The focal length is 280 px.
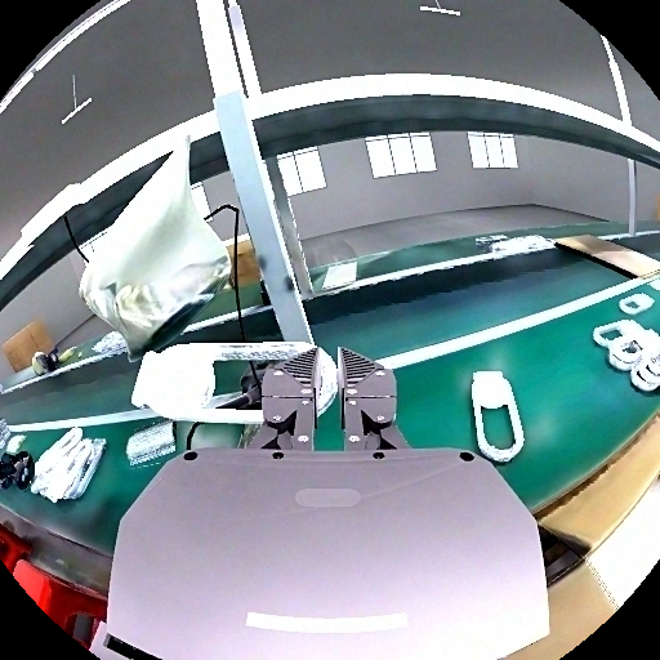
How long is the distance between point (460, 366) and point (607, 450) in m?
0.299

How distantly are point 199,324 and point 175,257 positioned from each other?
2.489 ft

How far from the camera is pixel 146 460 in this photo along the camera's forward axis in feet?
1.312

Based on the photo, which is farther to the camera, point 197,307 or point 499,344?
point 499,344

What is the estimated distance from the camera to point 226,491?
48 mm

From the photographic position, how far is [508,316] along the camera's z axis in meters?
0.554

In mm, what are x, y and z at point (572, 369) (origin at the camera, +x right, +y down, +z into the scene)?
(434, 70, 356)

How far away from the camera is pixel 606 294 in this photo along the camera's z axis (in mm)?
502

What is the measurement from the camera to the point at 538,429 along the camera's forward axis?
0.294 metres

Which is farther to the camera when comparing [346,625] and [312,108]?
[312,108]

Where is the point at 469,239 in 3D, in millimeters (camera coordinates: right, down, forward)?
(680, -442, 1178)

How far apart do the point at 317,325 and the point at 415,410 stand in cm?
39.3

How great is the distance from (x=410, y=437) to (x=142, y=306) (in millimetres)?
367

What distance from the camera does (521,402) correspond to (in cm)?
34.5

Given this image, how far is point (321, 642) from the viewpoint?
1.9 cm

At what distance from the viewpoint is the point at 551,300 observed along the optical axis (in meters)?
0.560

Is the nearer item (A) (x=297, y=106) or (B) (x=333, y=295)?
(A) (x=297, y=106)
